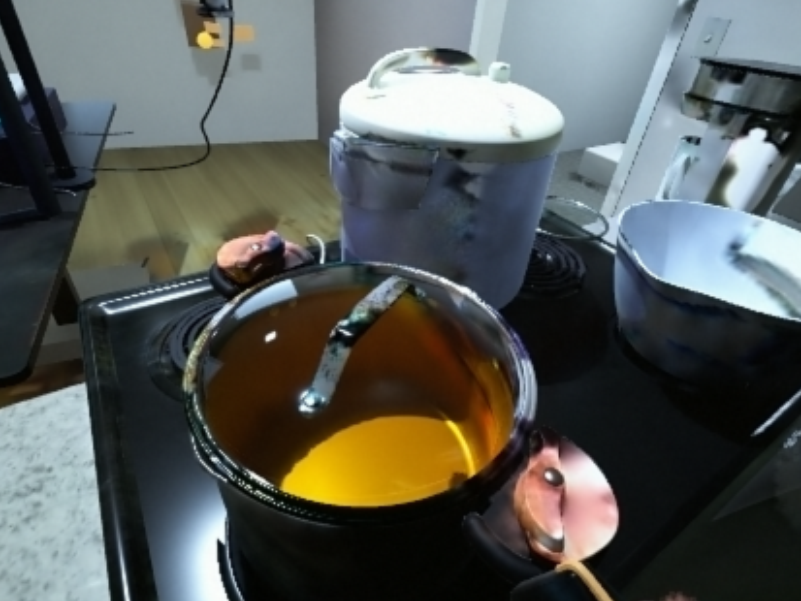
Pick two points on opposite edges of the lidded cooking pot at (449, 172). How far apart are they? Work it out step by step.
True size ≈ 23.3 cm
Edge pixels: (333, 140), (544, 198)
Apparent size = √((544 - 333)² + (198 - 140)²) = 219 px
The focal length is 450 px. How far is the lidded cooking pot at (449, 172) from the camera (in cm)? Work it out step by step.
Distance from the camera = focal length · true size / apparent size = 450 · 23.3 / 219 = 47.9 cm
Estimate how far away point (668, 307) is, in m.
0.445
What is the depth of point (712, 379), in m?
0.476
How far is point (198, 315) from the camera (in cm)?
52.7
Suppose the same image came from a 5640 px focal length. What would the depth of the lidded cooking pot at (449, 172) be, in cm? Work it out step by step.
Distance from the camera = focal length · true size / apparent size = 5640 · 23.3 / 219 = 600.1 cm
